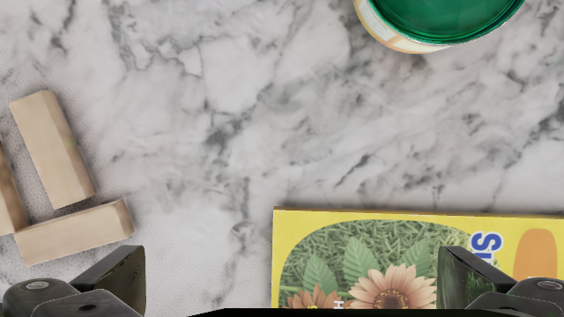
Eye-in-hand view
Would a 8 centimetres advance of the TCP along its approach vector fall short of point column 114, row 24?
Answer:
yep
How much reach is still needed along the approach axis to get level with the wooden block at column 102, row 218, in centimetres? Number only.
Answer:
15.6
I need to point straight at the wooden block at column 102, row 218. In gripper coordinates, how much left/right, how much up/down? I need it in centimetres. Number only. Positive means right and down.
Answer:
(-12.0, 1.5)
